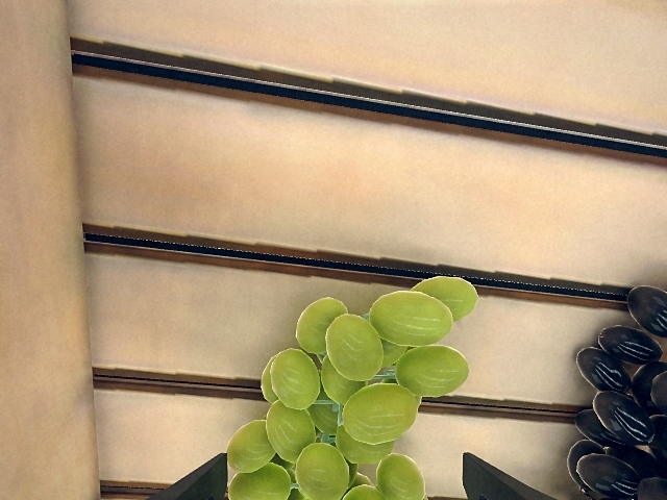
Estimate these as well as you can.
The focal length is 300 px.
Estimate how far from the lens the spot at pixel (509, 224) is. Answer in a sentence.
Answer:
The spot at pixel (509, 224) sits 141 millimeters from the camera.
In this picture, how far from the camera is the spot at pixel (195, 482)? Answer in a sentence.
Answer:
The camera is separated from the spot at pixel (195, 482) by 97 millimeters.
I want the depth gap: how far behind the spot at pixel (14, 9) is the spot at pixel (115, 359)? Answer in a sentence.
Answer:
The depth gap between the spot at pixel (14, 9) and the farther spot at pixel (115, 359) is 55 millimeters.
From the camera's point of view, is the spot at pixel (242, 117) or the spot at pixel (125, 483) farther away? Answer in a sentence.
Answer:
Out of the spot at pixel (125, 483) and the spot at pixel (242, 117), the one further from the camera is the spot at pixel (125, 483).
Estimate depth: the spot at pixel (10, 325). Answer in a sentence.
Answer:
The depth of the spot at pixel (10, 325) is 103 millimeters.
